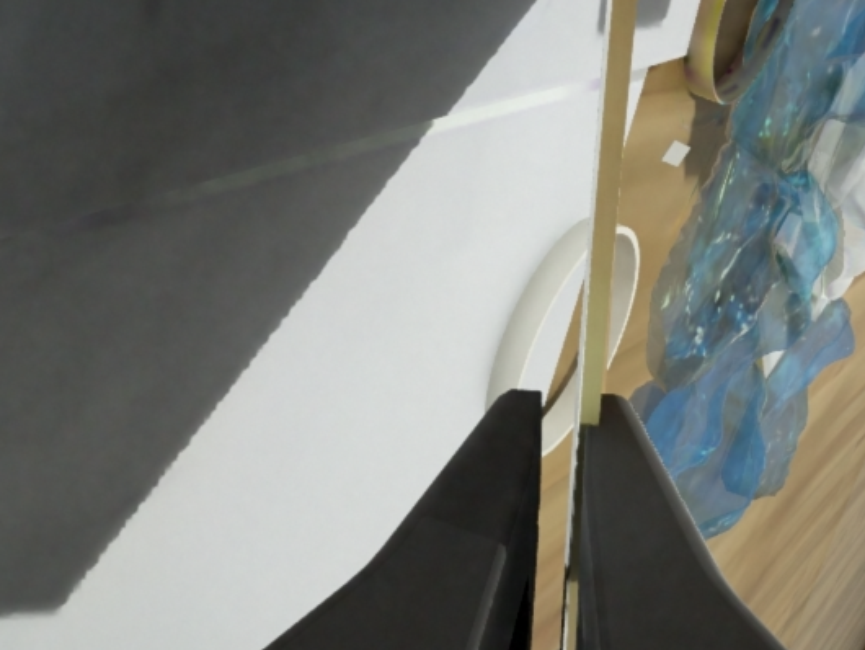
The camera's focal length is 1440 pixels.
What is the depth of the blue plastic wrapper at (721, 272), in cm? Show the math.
Physical size ≈ 9.7 cm
Opposite edges: (663, 390), (772, 171)
Size in the image = √((772 - 663)² + (390 - 171)²) = 245 px
Distance from the camera = focal length · physical size / size in the image = 1440 · 9.7 / 245 = 57.0 cm
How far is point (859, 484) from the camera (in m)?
1.472
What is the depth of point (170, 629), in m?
0.319
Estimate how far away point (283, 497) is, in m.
0.341
